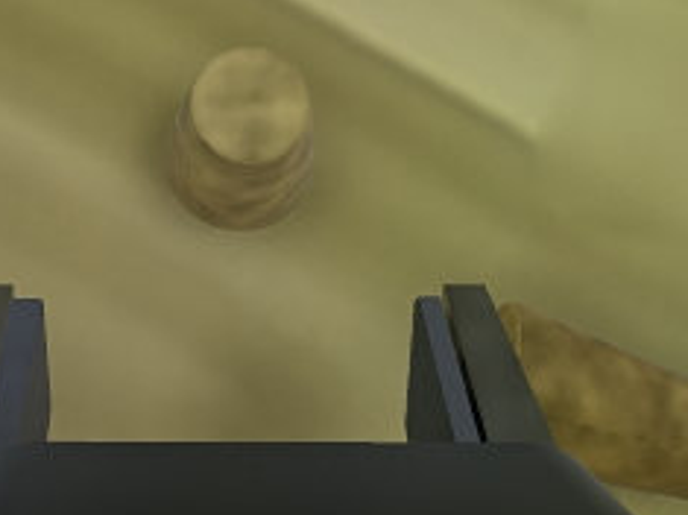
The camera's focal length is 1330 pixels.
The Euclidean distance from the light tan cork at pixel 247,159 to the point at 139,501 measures 5.0 inches.
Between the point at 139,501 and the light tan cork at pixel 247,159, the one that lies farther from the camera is the light tan cork at pixel 247,159.
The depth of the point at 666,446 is 7.4 inches.
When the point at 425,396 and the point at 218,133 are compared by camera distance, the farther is the point at 218,133.
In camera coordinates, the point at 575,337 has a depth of 7.5 inches.
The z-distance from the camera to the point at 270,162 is 6.6 inches.
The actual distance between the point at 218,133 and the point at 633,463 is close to 2.9 inches.
